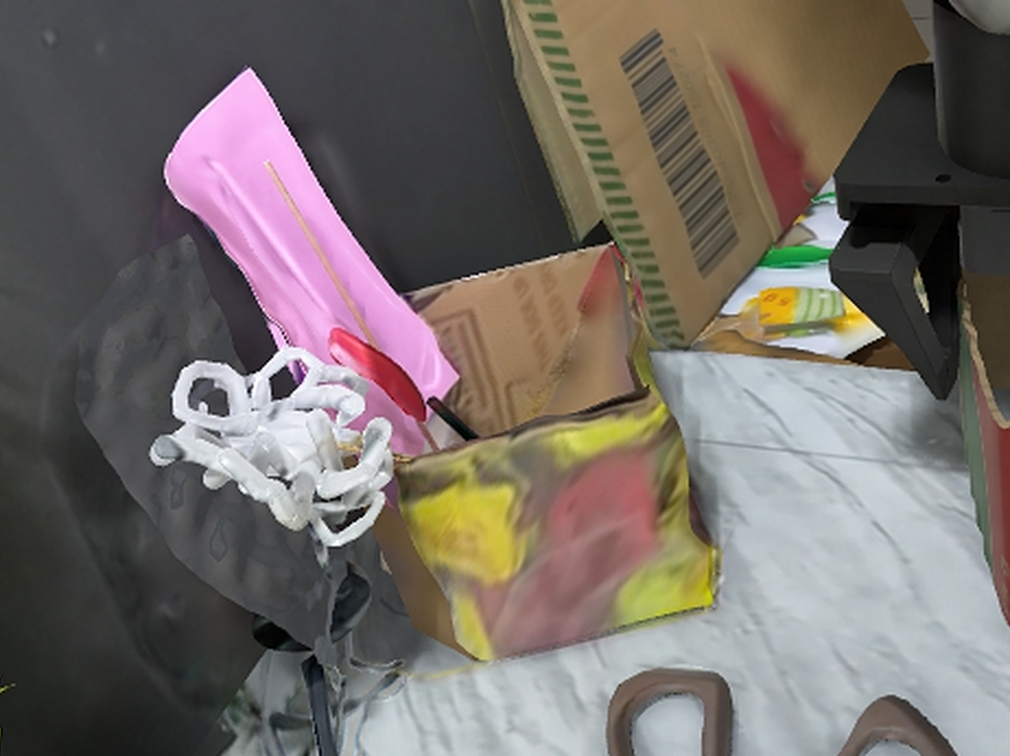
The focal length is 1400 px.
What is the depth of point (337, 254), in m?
0.527
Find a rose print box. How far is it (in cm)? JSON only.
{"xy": [549, 503], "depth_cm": 49.6}
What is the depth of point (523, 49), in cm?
62.6
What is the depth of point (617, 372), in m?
0.579
